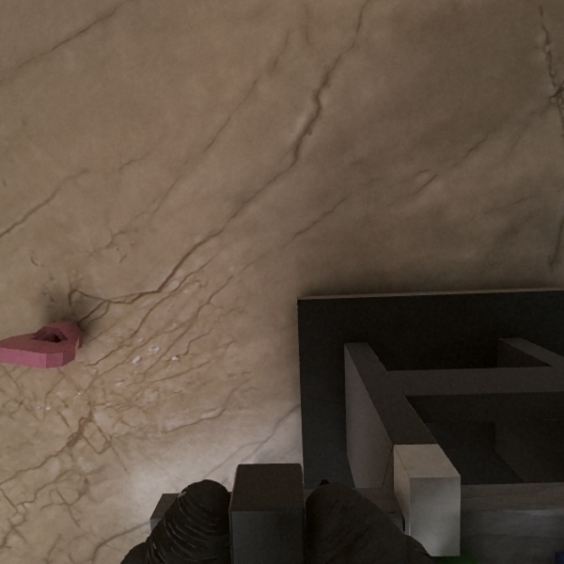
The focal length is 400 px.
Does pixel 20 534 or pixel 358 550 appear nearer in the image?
pixel 358 550

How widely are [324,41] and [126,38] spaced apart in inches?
4.78

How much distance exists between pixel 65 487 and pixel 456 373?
0.885 feet

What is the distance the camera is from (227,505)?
9.7 centimetres

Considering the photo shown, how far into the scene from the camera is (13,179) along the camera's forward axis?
0.833ft

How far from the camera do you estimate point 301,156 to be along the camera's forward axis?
248 millimetres

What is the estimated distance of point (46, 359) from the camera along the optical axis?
221mm

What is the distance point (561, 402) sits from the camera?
0.163 meters

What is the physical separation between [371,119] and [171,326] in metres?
0.182

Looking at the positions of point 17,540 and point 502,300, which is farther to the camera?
point 17,540

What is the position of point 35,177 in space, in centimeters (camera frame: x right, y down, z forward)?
(-15.9, -6.7, 25.3)

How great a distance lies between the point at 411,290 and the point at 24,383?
0.266 metres

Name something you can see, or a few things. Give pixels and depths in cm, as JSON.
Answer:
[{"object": "pink toy", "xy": [44, 351], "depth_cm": 22.3}]

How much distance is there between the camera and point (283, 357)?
0.263m

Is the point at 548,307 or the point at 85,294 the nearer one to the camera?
the point at 548,307

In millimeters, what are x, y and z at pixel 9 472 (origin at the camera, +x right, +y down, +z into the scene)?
(-191, 134, 277)

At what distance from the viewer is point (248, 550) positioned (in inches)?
3.49

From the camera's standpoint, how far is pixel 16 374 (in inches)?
10.59
